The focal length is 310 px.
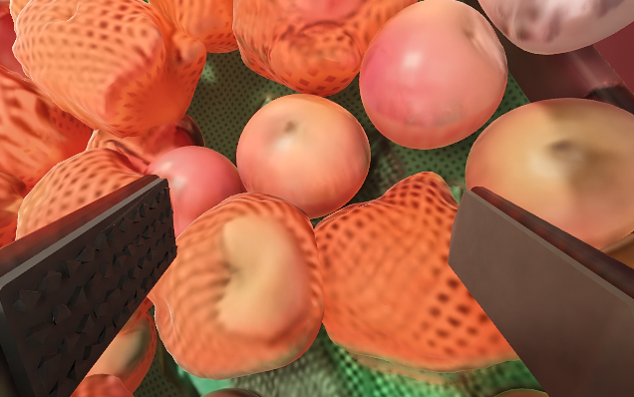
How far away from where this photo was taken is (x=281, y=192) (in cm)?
17.5

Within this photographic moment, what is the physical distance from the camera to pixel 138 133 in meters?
0.197

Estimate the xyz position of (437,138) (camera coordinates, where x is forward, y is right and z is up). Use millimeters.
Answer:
(162, 63, 32)

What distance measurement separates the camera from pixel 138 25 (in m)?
0.168

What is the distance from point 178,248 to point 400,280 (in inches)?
4.30

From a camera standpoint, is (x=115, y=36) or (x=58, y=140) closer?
(x=115, y=36)

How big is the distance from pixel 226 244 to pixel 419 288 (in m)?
0.092

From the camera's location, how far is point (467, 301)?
13.9 cm

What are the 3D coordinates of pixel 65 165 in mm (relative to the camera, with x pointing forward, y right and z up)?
(174, -143, 19)

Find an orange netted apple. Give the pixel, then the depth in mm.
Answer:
(204, 308), 136 mm

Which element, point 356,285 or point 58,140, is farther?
point 58,140

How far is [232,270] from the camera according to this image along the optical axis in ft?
0.480

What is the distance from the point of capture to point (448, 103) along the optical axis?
0.146 metres

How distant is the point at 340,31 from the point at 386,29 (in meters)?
0.025

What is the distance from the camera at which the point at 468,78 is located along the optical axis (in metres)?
0.143

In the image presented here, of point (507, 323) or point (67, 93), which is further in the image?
point (67, 93)

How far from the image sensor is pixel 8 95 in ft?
0.582

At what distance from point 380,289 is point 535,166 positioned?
8.8cm

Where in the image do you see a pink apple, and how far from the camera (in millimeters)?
(464, 69), 141 millimeters
